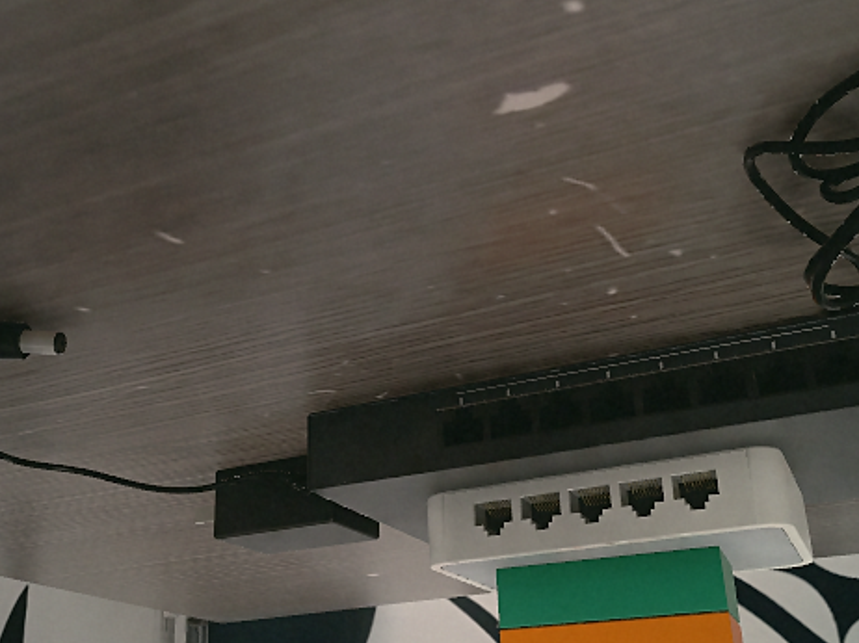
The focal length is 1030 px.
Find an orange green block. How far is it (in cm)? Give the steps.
Position in the image: (566, 603)
Edge pixels: (496, 591), (734, 584)
Span in pixels = √((734 - 496)² + (591 - 584)²) = 238 px
Physical span ≈ 6.7 cm
Depth = focal length · physical span / span in pixels = 1030 · 6.7 / 238 = 29.0 cm
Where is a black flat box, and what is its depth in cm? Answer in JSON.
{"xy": [716, 402], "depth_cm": 27.0}
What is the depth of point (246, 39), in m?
0.155
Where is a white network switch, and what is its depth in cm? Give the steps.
Position in the image: (625, 510)
Edge pixels: (429, 541), (803, 503)
Span in pixels = √((803 - 429)² + (541 - 503)²) = 376 px
Physical span ≈ 10.2 cm
Depth = focal length · physical span / span in pixels = 1030 · 10.2 / 376 = 27.9 cm
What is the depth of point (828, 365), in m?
0.261
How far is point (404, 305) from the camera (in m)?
0.247
